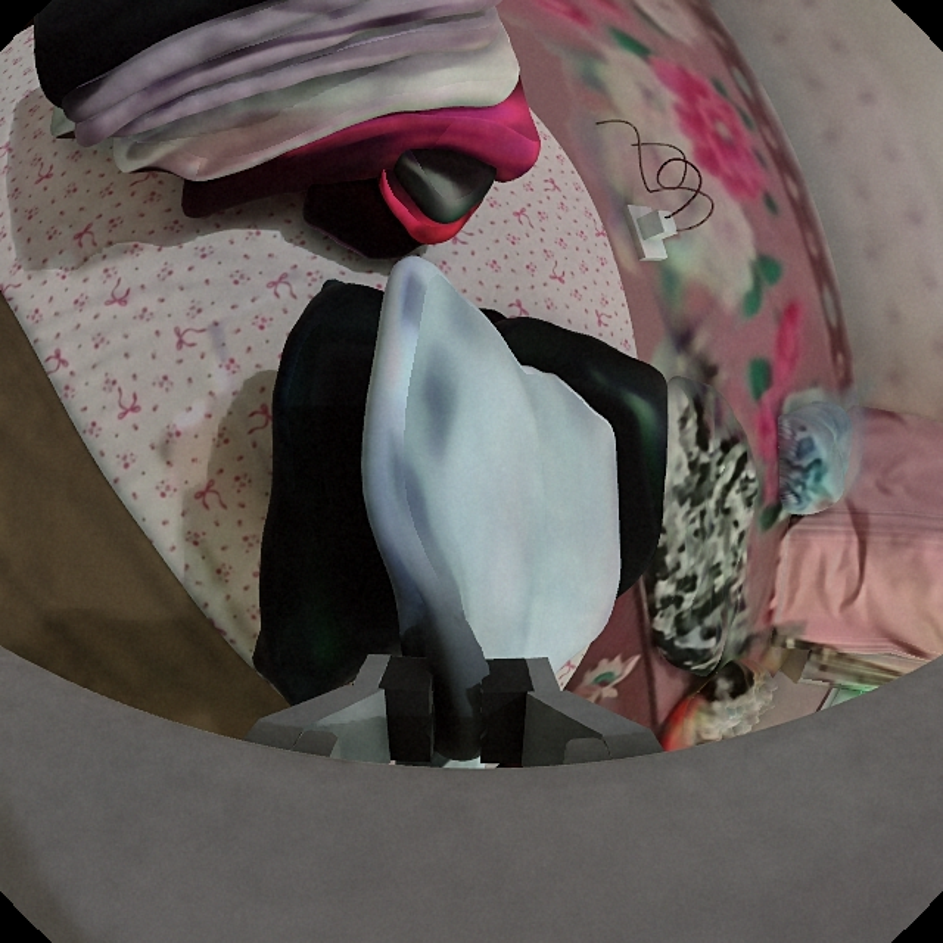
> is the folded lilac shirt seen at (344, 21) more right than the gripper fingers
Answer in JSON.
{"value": false}
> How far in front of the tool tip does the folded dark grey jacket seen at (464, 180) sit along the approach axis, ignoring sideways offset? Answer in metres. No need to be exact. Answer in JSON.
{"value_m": 0.23}
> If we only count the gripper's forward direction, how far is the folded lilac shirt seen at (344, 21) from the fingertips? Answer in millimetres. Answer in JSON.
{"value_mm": 80}
